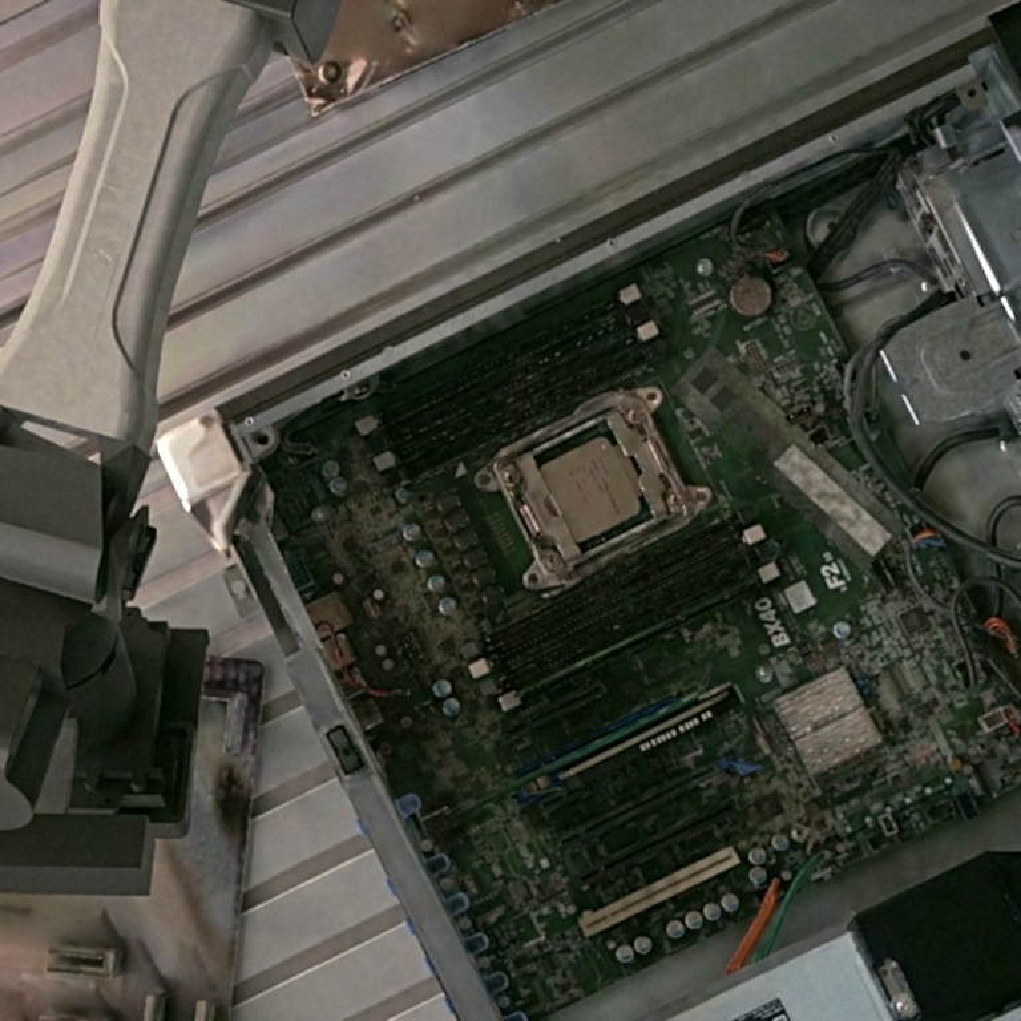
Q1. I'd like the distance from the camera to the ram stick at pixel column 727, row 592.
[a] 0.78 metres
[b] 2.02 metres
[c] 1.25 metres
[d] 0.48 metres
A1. b

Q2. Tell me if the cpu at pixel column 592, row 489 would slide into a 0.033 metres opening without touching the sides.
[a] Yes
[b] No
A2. b

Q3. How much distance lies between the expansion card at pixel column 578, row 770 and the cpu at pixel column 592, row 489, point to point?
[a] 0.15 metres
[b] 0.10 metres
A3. a

